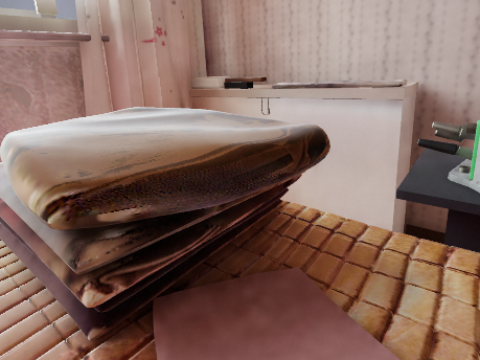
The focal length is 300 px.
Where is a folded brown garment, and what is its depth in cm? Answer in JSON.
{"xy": [94, 179], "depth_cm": 18.1}
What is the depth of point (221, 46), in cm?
150.2
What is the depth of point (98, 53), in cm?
107.9
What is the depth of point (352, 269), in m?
0.241
